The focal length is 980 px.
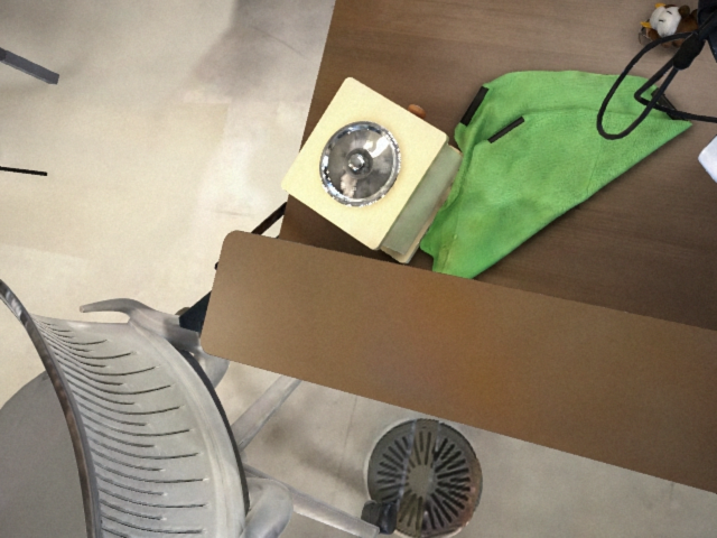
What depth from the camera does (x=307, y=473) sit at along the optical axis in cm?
196.0

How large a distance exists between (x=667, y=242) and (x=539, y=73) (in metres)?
0.249

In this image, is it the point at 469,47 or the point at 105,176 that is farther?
the point at 105,176

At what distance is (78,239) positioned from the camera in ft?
7.435

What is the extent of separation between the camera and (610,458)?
0.950m

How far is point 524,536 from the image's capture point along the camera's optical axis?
177.9cm

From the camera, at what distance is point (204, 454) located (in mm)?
1465

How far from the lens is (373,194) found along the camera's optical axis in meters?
1.099

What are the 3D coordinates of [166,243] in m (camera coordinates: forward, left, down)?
(2.172, 0.425, -0.056)

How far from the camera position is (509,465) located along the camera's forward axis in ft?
5.937

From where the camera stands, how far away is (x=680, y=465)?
0.925 meters

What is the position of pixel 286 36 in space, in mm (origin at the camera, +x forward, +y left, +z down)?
(2135, 157, -505)

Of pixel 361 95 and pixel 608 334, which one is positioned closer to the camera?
pixel 608 334

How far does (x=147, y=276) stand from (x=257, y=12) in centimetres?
63.1

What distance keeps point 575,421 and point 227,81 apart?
4.677 feet

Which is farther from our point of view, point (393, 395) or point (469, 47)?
point (469, 47)

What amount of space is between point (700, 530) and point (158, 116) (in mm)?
1420
